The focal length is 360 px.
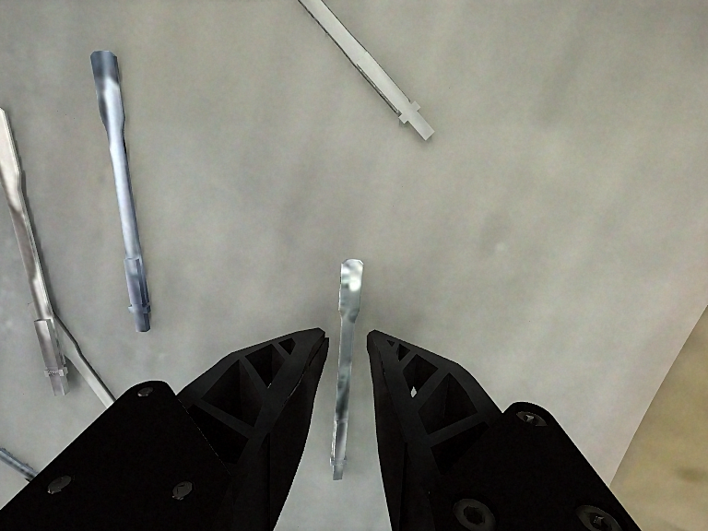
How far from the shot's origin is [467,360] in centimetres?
13.6

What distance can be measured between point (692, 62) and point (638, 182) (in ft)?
0.119

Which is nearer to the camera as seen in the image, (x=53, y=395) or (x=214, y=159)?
(x=214, y=159)

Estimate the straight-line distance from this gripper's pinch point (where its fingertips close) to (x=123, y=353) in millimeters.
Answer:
89

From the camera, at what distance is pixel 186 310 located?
133 millimetres

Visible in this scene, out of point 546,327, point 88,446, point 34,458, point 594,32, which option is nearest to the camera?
point 88,446

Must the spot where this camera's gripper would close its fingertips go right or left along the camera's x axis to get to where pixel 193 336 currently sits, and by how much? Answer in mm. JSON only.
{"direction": "left", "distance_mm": 59}

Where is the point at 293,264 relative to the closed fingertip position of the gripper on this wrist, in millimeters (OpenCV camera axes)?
(-19, -28, 0)

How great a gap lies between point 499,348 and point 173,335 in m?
0.124

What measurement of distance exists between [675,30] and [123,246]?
0.622 ft

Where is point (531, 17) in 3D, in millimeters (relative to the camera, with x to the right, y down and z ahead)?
(53, -73, 105)

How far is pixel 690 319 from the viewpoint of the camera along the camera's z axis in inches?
5.00

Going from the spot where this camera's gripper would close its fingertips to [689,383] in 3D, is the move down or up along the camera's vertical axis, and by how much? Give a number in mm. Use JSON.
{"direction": "down", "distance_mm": 19}

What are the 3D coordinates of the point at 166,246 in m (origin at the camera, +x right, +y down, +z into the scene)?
(-0.067, -0.007, 0.127)

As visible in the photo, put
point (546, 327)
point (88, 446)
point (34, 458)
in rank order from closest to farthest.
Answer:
point (88, 446)
point (546, 327)
point (34, 458)

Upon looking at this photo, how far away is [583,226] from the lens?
0.121 m

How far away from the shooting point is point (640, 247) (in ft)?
0.402

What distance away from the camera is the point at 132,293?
0.128 m

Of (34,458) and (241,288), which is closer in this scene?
(241,288)

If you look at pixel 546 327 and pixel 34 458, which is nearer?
pixel 546 327

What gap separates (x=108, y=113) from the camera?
4.47 inches

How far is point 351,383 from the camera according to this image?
0.460ft

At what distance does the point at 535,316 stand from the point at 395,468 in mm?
89

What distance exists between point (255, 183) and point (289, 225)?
0.018 meters

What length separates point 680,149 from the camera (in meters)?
0.114

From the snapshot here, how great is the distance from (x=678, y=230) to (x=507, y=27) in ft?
0.290

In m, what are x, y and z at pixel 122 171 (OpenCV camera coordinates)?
(-0.077, -0.031, 0.118)
